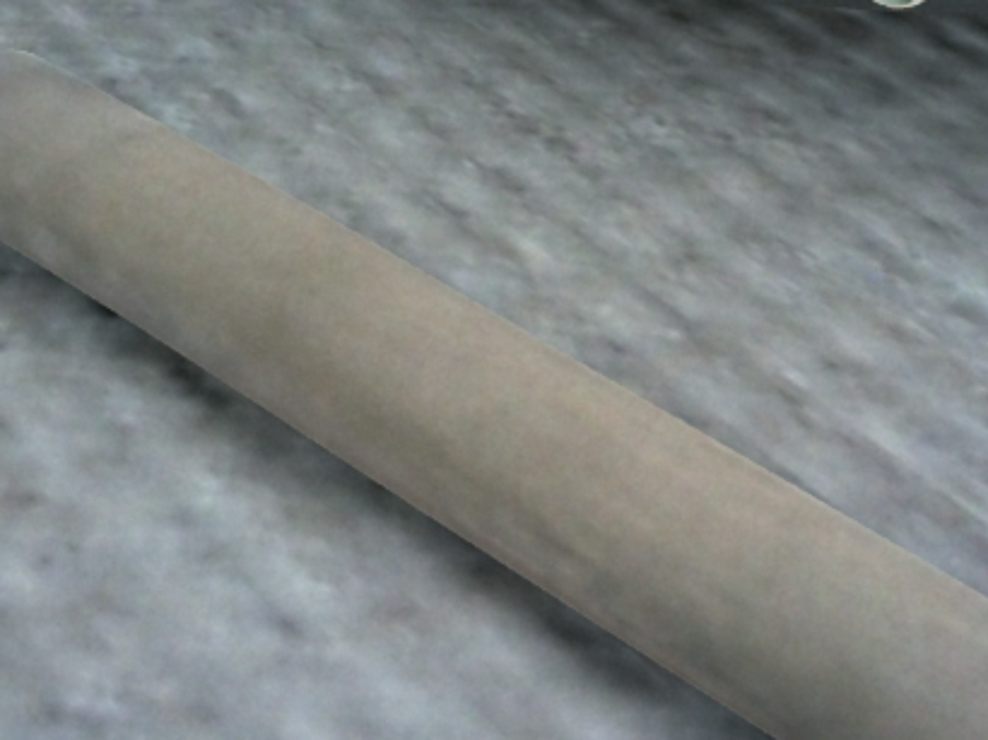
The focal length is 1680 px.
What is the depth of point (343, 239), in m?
0.126
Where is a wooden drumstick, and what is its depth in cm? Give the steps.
Location: (331, 345)
Edges: (588, 618), (696, 429)
Size in the image = √((696 - 588)² + (618 - 429)²) = 218 px
True size ≈ 1.5 cm
Distance from the camera = focal length · true size / size in the image = 1680 · 1.5 / 218 = 11.6 cm
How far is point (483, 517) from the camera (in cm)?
11.5
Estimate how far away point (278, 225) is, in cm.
12.6
